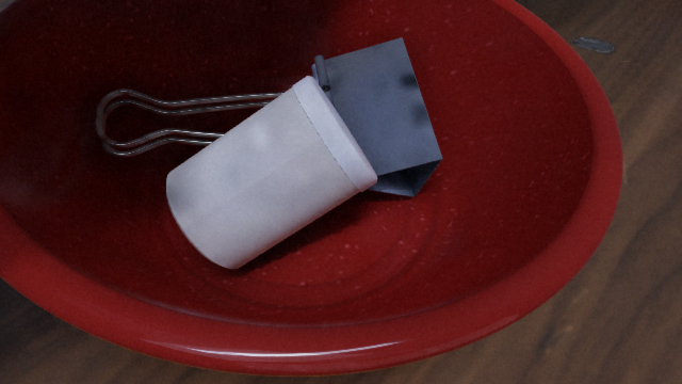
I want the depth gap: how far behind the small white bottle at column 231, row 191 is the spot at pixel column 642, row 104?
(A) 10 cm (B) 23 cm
A
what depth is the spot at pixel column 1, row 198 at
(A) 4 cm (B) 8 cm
B
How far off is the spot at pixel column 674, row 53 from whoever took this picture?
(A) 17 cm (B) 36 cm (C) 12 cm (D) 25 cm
D
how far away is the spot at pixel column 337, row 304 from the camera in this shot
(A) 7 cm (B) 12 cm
B
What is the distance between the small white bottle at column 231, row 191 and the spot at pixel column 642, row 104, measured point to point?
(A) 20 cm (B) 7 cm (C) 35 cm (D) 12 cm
A
